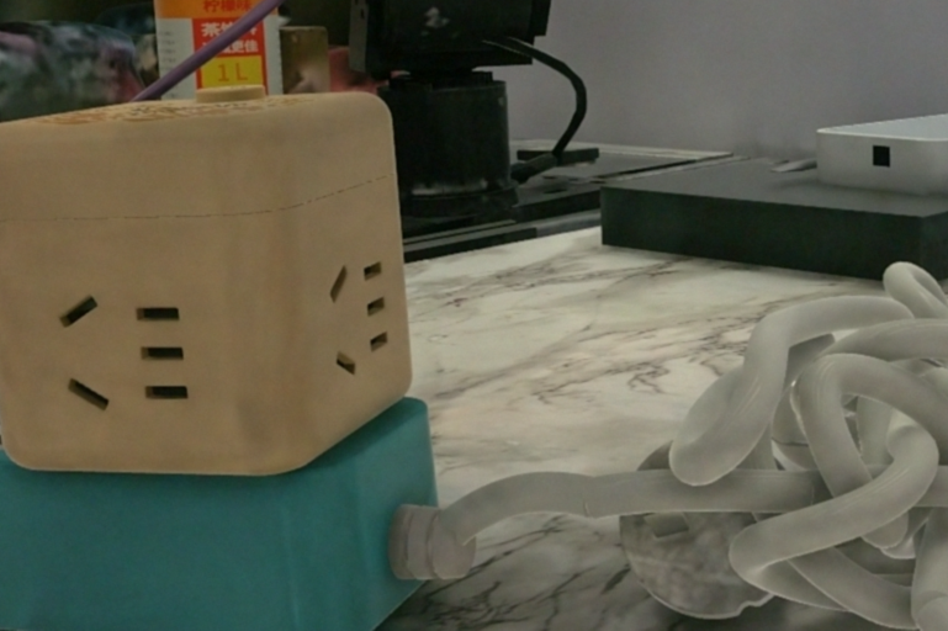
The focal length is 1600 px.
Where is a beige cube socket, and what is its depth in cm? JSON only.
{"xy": [244, 282], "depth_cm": 24.7}
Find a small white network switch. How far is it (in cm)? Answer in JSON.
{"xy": [919, 170], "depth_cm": 62.1}
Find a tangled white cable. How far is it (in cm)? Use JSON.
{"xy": [910, 337], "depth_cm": 27.1}
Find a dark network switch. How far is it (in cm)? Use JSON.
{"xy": [795, 203], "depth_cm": 60.8}
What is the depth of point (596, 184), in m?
0.826
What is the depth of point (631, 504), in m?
0.258
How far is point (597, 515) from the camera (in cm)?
26.1
